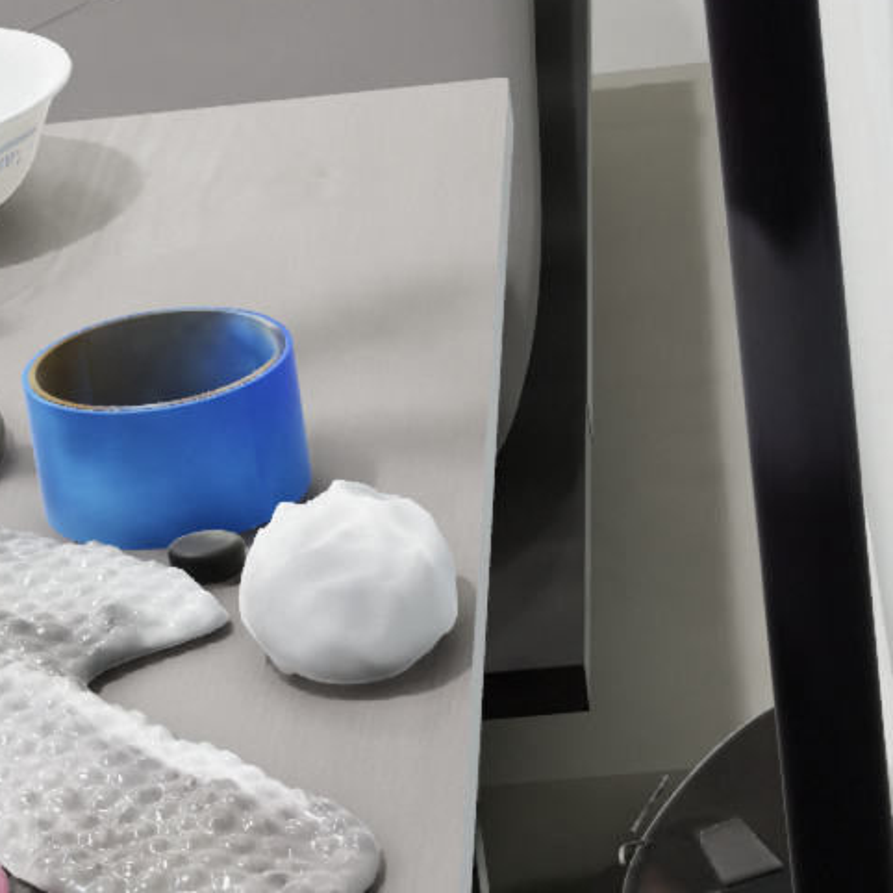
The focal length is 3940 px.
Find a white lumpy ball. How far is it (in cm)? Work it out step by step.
Pixel: (304, 606)
Edge pixels: (240, 581), (455, 581)
Apparent size = 455 − 240 = 215 px
Actual size ≈ 5.7 cm
Depth = focal length × actual size ÷ apparent size = 3940 × 5.7 ÷ 215 = 104.5 cm
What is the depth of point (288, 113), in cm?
148.4
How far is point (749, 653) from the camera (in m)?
2.650
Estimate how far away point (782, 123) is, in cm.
134.4
